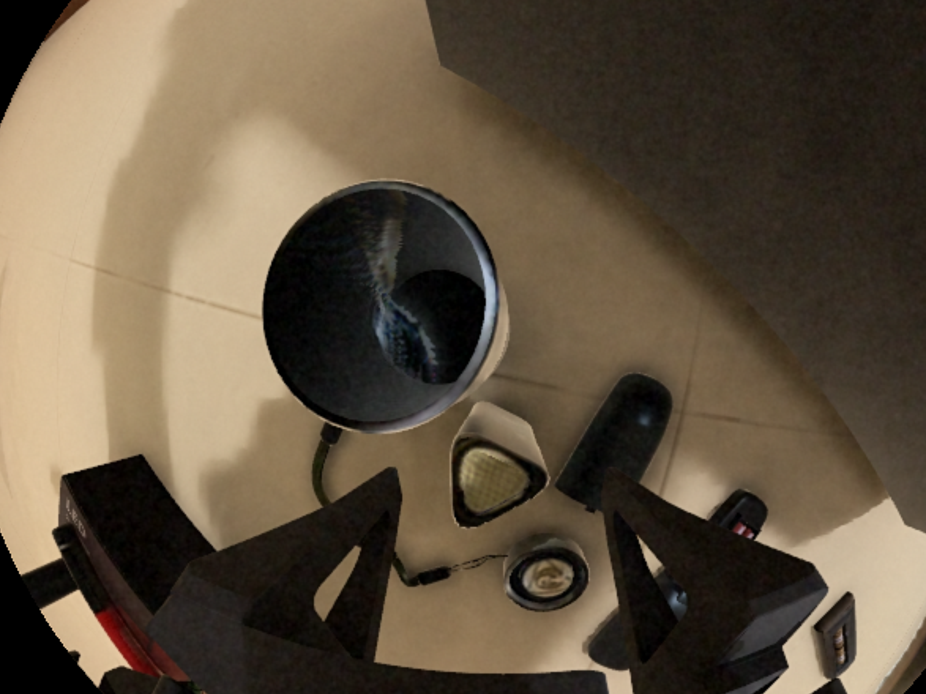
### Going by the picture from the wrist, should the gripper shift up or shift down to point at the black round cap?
down

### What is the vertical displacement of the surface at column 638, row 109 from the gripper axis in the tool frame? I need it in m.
up 0.122m

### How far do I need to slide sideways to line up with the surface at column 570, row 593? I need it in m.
right 0.040m

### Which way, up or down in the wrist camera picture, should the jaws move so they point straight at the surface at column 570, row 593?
down

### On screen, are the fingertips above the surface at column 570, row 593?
yes

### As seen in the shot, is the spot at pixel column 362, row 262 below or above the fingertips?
above

